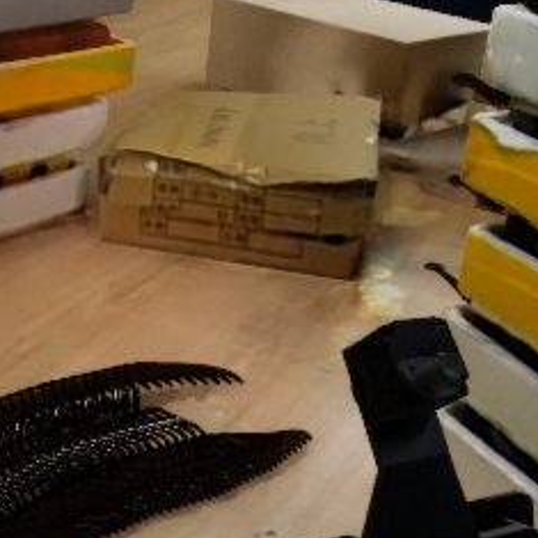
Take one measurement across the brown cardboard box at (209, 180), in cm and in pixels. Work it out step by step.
True span ≈ 33.1 cm
Opposite edges: (98, 174), (375, 189)
Span in the image = √((375 − 98)² + (189 − 174)²) = 277 px
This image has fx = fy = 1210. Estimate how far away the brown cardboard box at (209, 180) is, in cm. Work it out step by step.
Depth = focal length × true span ÷ span in the image = 1210 × 33.1 ÷ 277 = 144.6 cm
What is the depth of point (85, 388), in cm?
109.2
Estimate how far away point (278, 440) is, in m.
1.055
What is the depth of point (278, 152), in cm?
149.3
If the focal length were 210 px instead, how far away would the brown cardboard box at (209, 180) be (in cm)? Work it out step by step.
Depth = focal length × true span ÷ span in the image = 210 × 33.1 ÷ 277 = 25.1 cm
